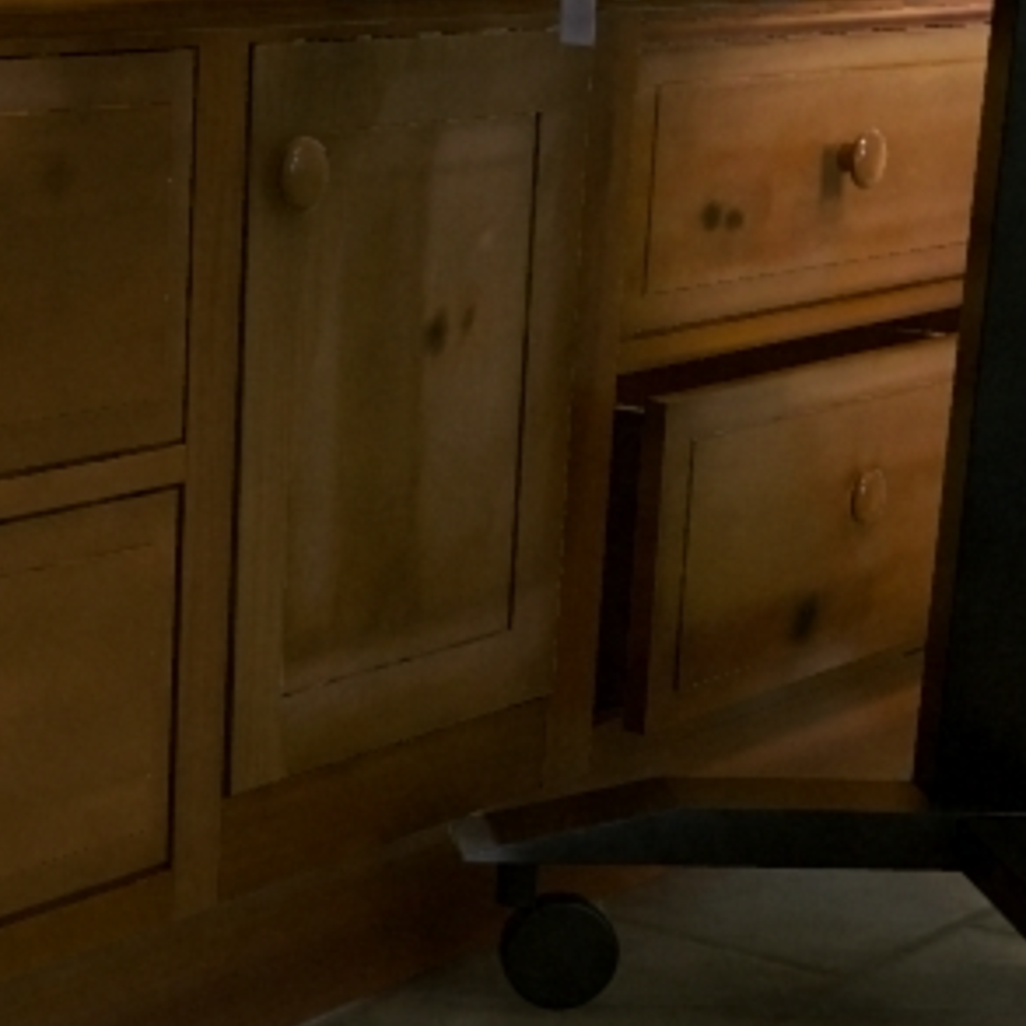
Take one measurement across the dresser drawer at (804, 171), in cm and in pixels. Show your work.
Physical size ~ 19.4 cm
Opposite edges: (795, 35), (813, 300)
Size in the image = sqrt((813 - 795)**2 + (300 - 35)**2) = 266 px
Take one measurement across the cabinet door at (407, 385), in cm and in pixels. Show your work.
Physical size ~ 42.7 cm
Opposite edges: (394, 742), (420, 35)
Size in the image = sqrt((420 - 394)**2 + (742 - 35)**2) = 707 px
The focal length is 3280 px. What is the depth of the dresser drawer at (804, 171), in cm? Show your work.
Distance = focal length * physical size / size in the image = 3280 * 19.4 / 266 = 239.2 cm
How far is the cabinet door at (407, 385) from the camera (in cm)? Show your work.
Distance = focal length * physical size / size in the image = 3280 * 42.7 / 707 = 198.1 cm
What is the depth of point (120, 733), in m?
1.836
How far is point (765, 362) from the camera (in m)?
2.655
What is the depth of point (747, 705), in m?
2.397
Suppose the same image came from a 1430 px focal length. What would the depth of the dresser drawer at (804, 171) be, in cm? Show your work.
Distance = focal length * physical size / size in the image = 1430 * 19.4 / 266 = 104.3 cm
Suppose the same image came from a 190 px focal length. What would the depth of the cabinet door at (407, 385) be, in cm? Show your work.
Distance = focal length * physical size / size in the image = 190 * 42.7 / 707 = 11.5 cm
